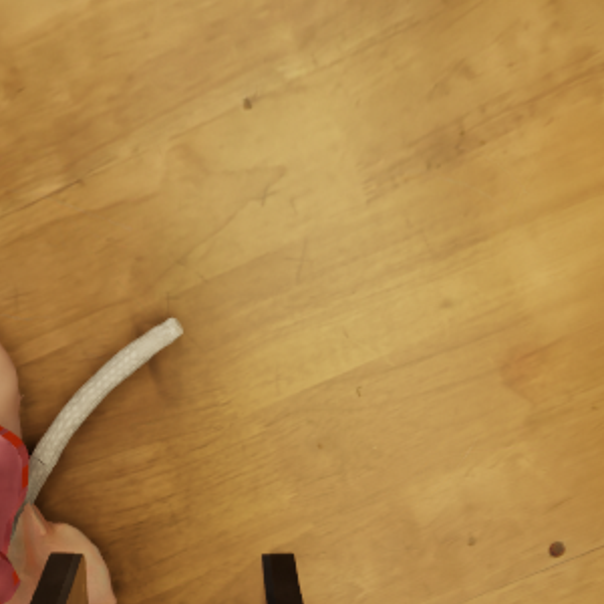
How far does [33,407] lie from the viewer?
0.442m

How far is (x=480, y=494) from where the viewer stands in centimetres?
46.8

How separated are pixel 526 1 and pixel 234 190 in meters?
0.174

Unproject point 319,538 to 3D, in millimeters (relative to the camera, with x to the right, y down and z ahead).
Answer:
(10, 136, 461)

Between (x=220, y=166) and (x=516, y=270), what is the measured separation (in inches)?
6.60

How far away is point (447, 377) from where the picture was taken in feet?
1.515

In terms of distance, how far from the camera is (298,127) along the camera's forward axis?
446 mm

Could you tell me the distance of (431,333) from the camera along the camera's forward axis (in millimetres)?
459

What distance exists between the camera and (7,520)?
379mm

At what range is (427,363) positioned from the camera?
1.510ft

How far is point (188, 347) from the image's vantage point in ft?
1.469

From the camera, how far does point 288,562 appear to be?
16.6 cm

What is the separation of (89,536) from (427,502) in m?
0.194

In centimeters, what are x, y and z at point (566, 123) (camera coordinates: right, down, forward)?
(13.5, -8.9, 45.9)

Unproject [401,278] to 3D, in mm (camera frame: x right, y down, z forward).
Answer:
(52, -11, 456)
